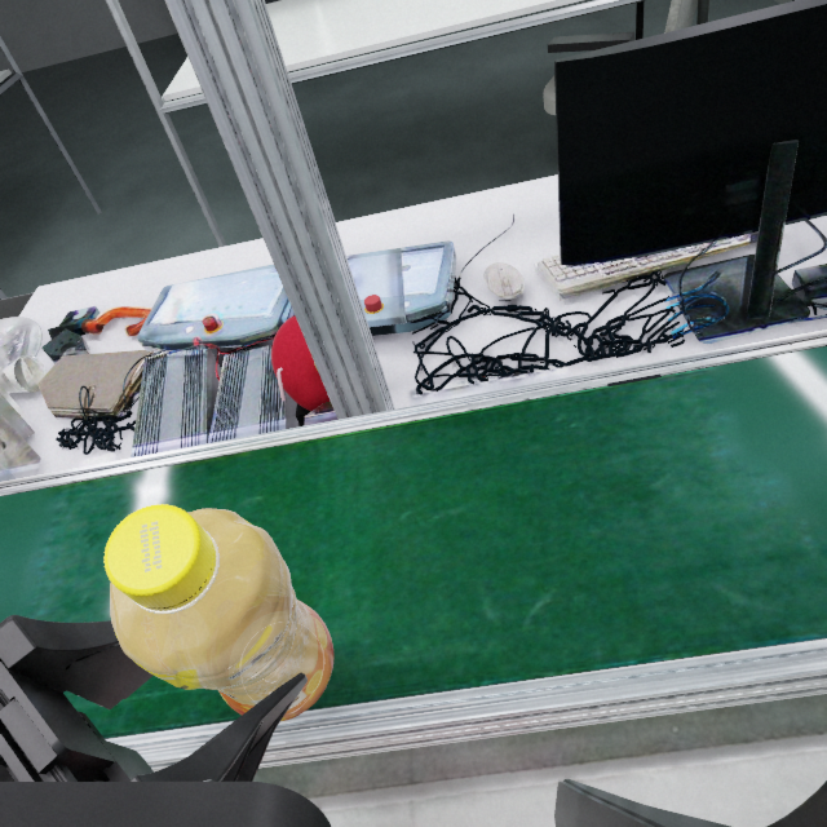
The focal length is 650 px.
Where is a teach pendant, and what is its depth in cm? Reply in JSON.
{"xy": [260, 315], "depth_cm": 113.7}
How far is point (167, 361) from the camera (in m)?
1.165
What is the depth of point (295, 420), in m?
1.063
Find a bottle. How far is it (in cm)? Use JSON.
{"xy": [255, 640], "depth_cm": 24.4}
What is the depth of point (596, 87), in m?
0.820
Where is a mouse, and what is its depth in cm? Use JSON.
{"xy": [500, 283], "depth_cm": 119.2}
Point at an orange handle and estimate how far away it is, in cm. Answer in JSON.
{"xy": [110, 313], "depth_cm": 143.1}
